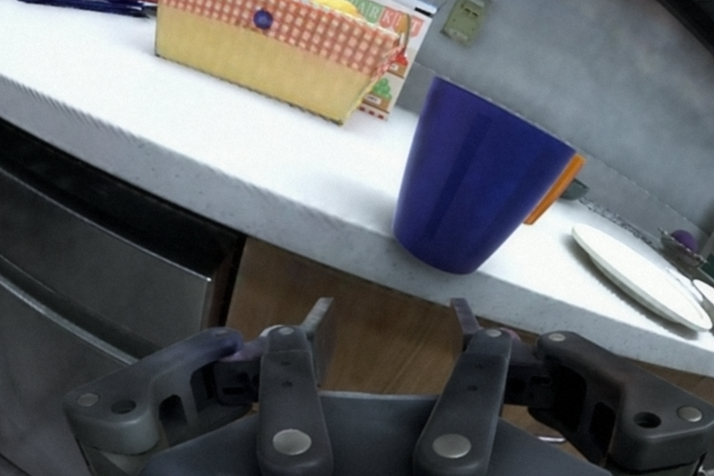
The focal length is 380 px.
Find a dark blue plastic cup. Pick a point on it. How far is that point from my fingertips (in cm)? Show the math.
Where the fingertips would meet: at (393, 320), depth ≈ 15.3 cm
Dark blue plastic cup: at (499, 175), depth ≈ 15.1 cm
Forward = object depth − fingertip depth = 15.1 − 15.3 = -0.2 cm
Right of the fingertips ≈ 4.3 cm
Down from the fingertips ≈ -5.9 cm
Total distance = √(forward² + right² + down²) = √((-0.2)² + 4.3² + (-5.9)²) = 7.3 cm
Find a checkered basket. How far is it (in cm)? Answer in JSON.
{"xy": [228, 36], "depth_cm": 31.5}
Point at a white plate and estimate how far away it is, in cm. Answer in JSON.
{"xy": [662, 294], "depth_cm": 35.2}
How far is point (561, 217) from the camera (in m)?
0.477
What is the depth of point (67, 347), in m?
0.209
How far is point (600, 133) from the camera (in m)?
0.846
